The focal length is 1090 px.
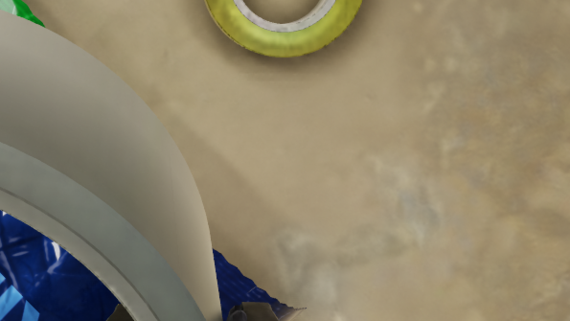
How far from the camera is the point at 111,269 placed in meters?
0.12

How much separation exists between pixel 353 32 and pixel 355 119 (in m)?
0.03

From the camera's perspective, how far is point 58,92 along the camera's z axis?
0.428 feet

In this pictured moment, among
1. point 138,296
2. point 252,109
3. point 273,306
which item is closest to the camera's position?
point 138,296

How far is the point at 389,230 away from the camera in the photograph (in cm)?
35.1

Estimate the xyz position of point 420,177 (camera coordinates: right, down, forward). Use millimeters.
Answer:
(43, 6, 350)

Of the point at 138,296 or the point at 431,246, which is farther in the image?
the point at 431,246

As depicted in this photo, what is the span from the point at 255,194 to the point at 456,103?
70 mm

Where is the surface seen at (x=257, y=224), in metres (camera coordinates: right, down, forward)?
(-0.009, 0.020, 0.347)

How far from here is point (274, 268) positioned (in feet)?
1.15

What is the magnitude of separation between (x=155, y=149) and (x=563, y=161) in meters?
0.24

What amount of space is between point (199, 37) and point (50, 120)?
21.9cm

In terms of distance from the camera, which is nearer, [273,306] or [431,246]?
[273,306]

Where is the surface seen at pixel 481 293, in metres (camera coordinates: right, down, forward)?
(0.063, 0.043, 0.357)

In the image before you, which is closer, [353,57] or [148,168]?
[148,168]

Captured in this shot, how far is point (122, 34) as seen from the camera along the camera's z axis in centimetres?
33.5

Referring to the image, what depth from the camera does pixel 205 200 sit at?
344mm

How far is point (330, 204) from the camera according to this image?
0.35m

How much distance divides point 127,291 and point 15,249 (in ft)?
0.62

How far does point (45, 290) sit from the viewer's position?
29.7cm

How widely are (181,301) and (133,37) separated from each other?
227 millimetres

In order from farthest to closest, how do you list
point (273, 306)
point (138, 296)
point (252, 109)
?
point (252, 109)
point (273, 306)
point (138, 296)

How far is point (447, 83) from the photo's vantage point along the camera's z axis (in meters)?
0.35
